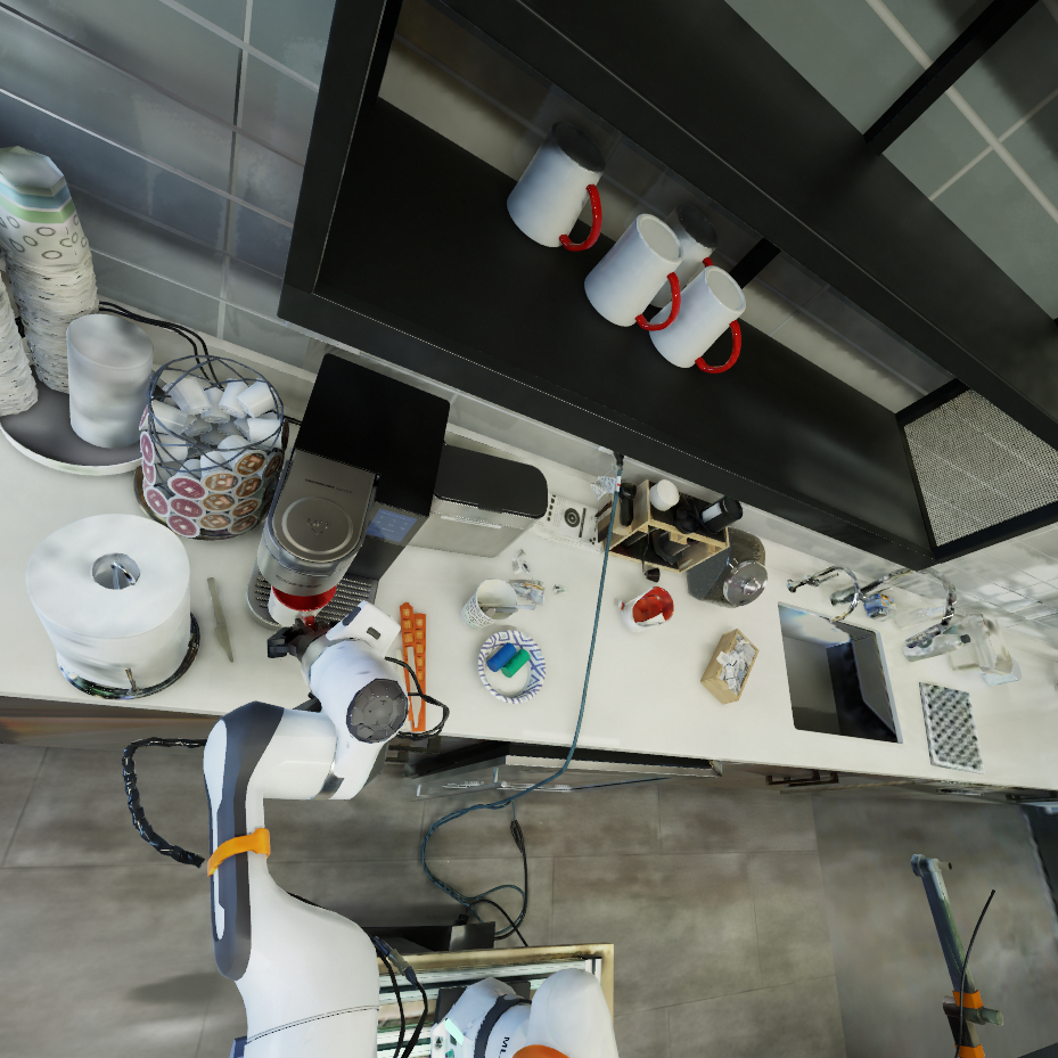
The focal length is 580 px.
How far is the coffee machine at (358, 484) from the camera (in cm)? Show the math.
True size ≈ 35.7 cm
Endpoints: (319, 594), (396, 380)
Size in the image = √((396 - 319)² + (594 - 380)²) = 227 px
Distance = focal length · true size / size in the image = 580 · 35.7 / 227 = 91.2 cm
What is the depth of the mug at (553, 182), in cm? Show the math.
True size ≈ 10.6 cm
Endpoints: (527, 166), (601, 211)
Size in the image = √((601 - 527)² + (211 - 166)²) = 87 px
Distance = focal length · true size / size in the image = 580 · 10.6 / 87 = 70.7 cm
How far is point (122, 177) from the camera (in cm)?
78.1
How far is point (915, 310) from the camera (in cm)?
58.3
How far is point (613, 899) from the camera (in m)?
2.051
